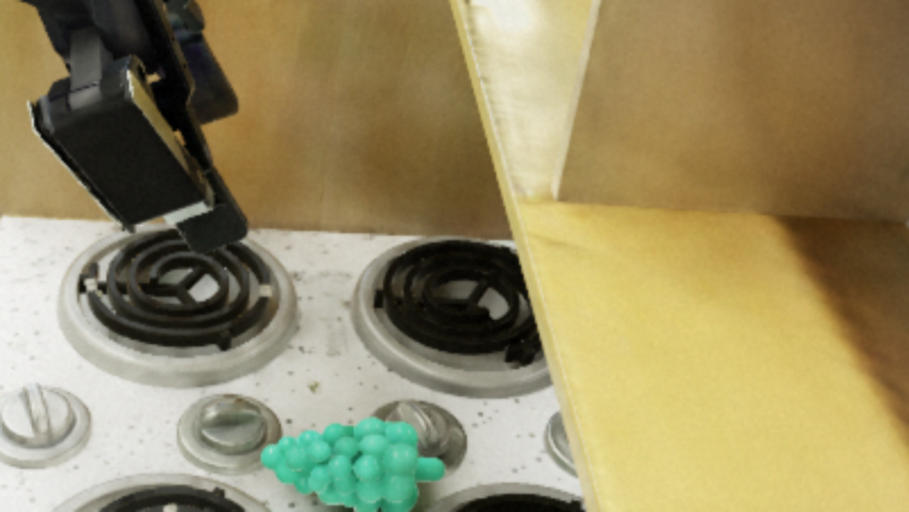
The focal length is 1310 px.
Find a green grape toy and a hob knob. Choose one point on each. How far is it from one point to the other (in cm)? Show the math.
Green grape toy: pixel (345, 465), depth ≈ 61.1 cm
Hob knob: pixel (46, 422), depth ≈ 63.7 cm
Gap across the image ≈ 14.6 cm
Depth gap = 63.7 − 61.1 = 2.6 cm
Straight-line distance = √(gap across the image² + depth gap²) = √(14.6² + 2.6²) = 14.8 cm
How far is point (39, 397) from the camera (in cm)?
64.3
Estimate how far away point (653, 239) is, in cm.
41.6
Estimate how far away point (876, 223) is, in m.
0.437
